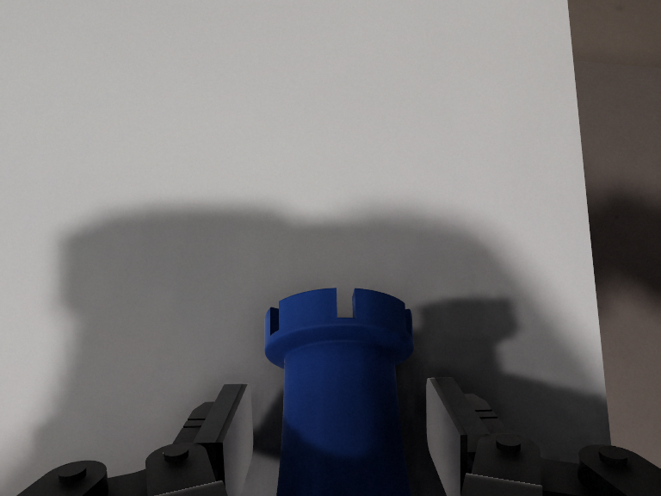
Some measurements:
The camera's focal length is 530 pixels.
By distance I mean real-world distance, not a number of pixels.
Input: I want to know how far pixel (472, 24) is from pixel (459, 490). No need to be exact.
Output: approx. 19 centimeters
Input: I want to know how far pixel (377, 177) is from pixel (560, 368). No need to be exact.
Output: approx. 9 centimeters
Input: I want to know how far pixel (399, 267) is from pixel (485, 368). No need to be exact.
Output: approx. 4 centimeters
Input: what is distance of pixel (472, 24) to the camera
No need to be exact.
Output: approx. 23 centimeters
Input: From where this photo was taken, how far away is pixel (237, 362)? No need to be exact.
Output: approx. 17 centimeters
